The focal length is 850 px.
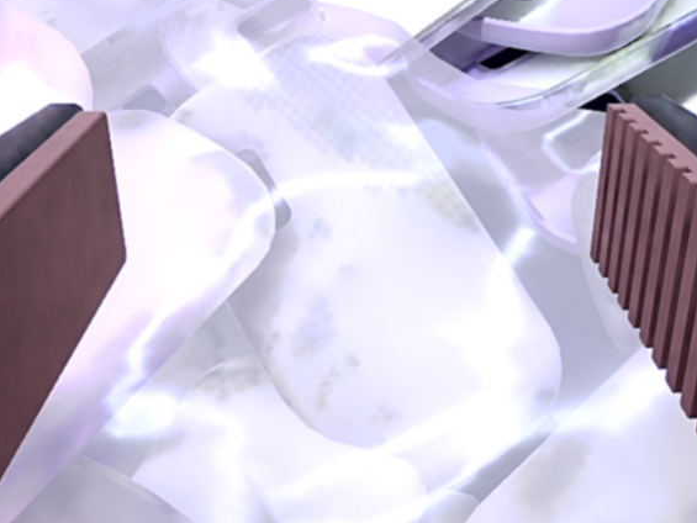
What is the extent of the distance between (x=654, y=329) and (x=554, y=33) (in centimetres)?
9.7

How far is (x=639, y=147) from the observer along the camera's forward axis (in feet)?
0.28

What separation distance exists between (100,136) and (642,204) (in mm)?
60

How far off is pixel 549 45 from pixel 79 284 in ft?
0.38

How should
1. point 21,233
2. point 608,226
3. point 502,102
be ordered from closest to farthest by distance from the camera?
1. point 21,233
2. point 608,226
3. point 502,102

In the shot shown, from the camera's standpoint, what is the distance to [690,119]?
8.8 cm

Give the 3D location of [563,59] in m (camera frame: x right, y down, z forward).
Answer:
(0.044, -0.042, 0.175)

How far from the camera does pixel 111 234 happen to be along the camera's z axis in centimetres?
10.0

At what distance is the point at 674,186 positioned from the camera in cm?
7.8

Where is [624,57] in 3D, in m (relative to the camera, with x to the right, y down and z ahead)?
(0.051, -0.038, 0.157)

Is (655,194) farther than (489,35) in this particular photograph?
No

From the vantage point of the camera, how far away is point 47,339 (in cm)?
7.9

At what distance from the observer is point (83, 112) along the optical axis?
9.8 cm

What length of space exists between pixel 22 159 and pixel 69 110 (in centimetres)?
1.7

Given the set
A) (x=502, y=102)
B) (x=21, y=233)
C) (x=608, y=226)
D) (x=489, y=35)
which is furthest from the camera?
(x=489, y=35)

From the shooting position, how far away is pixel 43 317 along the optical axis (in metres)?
0.08

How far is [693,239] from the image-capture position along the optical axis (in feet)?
0.24

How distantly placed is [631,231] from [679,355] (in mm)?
18

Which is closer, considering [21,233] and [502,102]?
[21,233]

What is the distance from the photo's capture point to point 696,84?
182mm

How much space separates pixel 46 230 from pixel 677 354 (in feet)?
0.20

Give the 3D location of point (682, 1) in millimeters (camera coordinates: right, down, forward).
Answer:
(70, -54, 177)

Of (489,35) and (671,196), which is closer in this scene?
(671,196)
